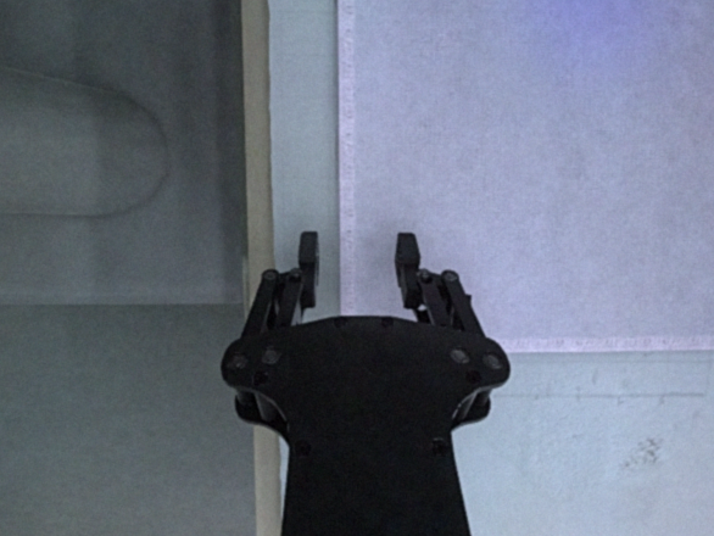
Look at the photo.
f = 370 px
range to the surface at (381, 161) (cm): 19
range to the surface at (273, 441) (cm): 23
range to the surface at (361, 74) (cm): 18
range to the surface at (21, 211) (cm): 46
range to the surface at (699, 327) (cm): 21
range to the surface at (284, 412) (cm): 10
